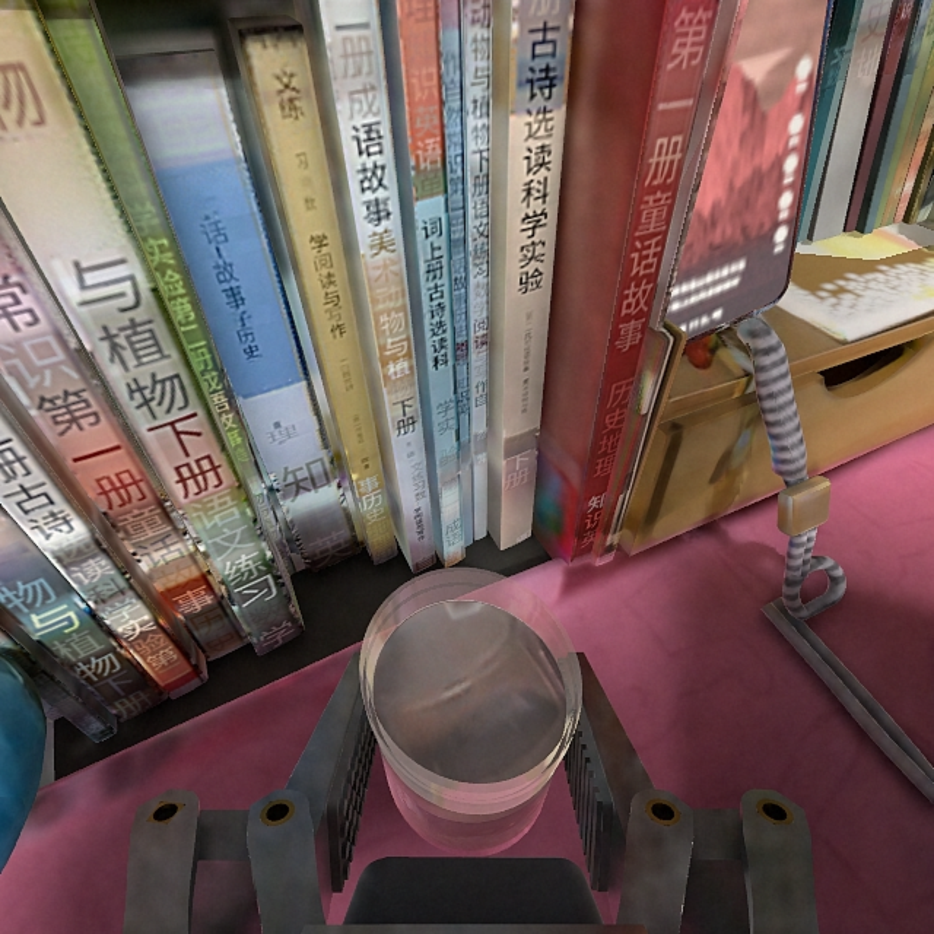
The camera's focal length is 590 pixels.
(1) Lateral shift needed to align the end effector with the red storybook at <615, 158>?
Solution: Compared with the fingertips, the red storybook at <615, 158> sits off to the side by 38 mm to the right.
(2) Q: in the gripper frame, how should the end effector translate to align with the storybook at <202, 475>?
Solution: Pointing the fingers straight at the storybook at <202, 475> calls for a shift of 82 mm to the left and 57 mm up.
(3) Which direction along each gripper axis, and how far, to get the fingertips on the smartphone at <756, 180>?
Solution: Measured from the fingertips in the gripper frame, the smartphone lies 105 mm to the right, 154 mm up and 80 mm forward.
(4) Vertically, in the gripper's view, how far is the red storybook at <615, 158> from the jaws' center line?
Solution: The TCP, moving up or down in the tool frame to center on the red storybook at <615, 158>, needs to go 145 mm up.
(5) Tell me how far into the scene the red storybook at <615, 158> sits, measured from the camera.
Solution: In camera coordinates, the red storybook at <615, 158> has a depth of 154 mm.
(6) The storybook at <202, 475> — how far ahead of the fingertips along the approach axis?
Solution: Moving straight along its axis, the tool tip reaches the level of the storybook at <202, 475> after 25 mm.
